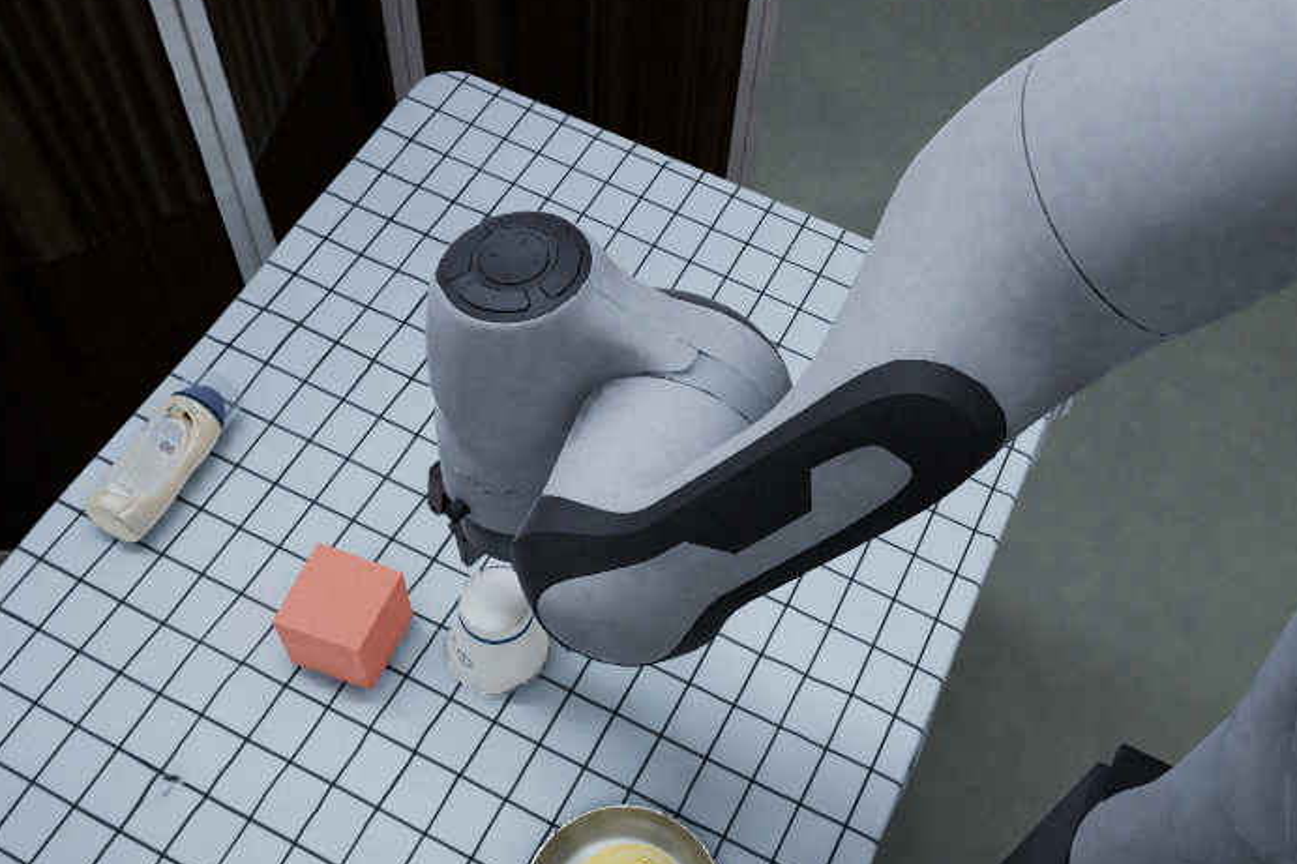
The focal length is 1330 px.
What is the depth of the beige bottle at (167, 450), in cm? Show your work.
Real size: about 12.1 cm
Edge pixels: (104, 530), (206, 403)
Size in pixels = sqrt((206 - 104)^2 + (530 - 403)^2) = 163 px
Depth = focal length * real size / size in pixels = 1330 * 12.1 / 163 = 98.7 cm
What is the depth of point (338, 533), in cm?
102.9
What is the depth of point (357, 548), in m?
1.024
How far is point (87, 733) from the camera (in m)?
0.931
